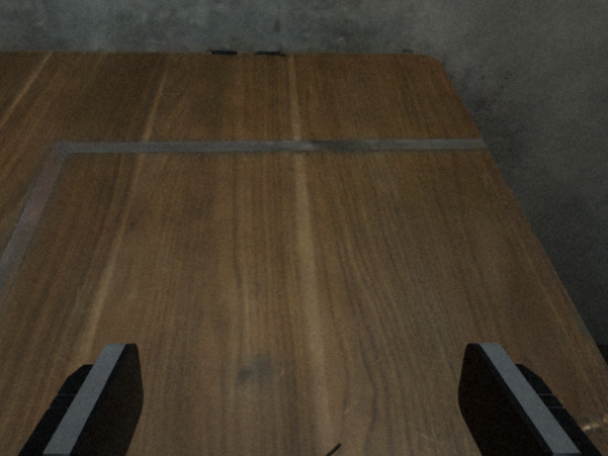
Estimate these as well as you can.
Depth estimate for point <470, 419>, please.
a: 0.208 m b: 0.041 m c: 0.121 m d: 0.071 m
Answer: c
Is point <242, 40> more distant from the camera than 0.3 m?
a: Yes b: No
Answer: a
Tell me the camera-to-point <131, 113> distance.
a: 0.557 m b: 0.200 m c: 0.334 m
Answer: a
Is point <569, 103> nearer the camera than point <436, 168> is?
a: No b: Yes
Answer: a
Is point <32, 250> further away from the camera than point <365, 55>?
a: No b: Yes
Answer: a
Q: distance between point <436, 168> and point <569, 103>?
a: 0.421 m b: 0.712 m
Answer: a
